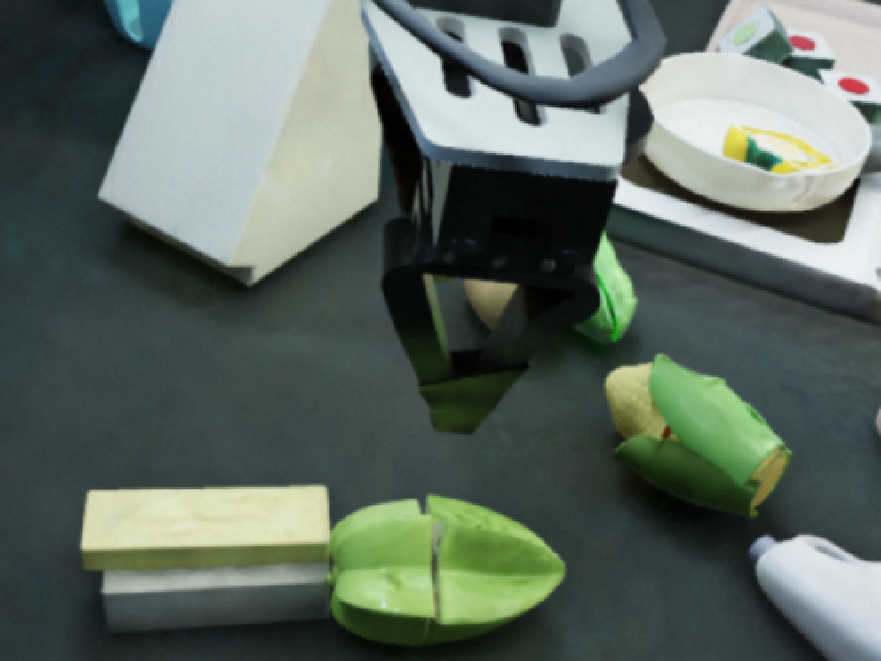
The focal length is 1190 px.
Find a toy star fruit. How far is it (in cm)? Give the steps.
Location: (395, 590)
Opposite edges: (376, 504), (382, 643)
Size in pixels = √((382 − 376)² + (643 − 504)²) = 139 px
Real size ≈ 4.5 cm
Depth = focal length × real size / size in pixels = 1190 × 4.5 / 139 = 38.5 cm
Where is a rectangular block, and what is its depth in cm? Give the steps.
Location: (150, 587)
Opposite edges: (103, 602), (330, 588)
Size in pixels = √((330 − 103)² + (602 − 588)²) = 227 px
Real size ≈ 7.0 cm
Depth = focal length × real size / size in pixels = 1190 × 7.0 / 227 = 36.7 cm
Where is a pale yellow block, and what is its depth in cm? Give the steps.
Location: (132, 530)
Opposite edges: (83, 531), (328, 524)
Size in pixels = √((328 − 83)² + (531 − 524)²) = 245 px
Real size ≈ 7.5 cm
Depth = focal length × real size / size in pixels = 1190 × 7.5 / 245 = 36.4 cm
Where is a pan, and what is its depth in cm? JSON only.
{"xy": [686, 153], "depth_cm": 54.5}
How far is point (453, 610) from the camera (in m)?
0.372
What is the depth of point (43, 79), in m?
0.635
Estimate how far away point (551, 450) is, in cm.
47.4
